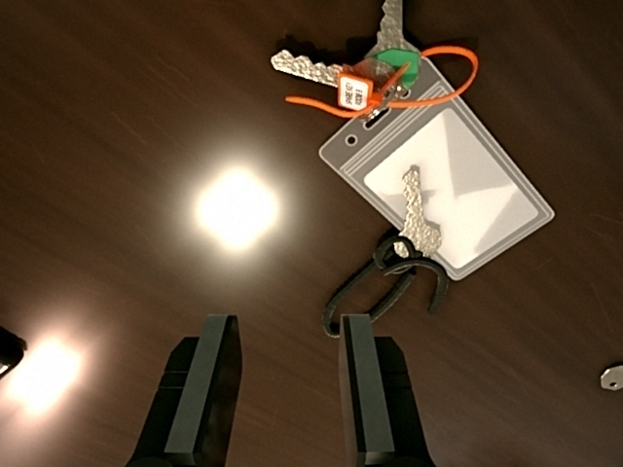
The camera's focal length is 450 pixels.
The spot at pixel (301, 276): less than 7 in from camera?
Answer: No
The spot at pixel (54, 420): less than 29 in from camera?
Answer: Yes
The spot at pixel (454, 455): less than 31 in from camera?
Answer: Yes
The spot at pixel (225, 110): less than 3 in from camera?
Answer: No
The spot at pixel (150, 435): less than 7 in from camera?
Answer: Yes
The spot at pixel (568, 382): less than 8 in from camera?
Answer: No
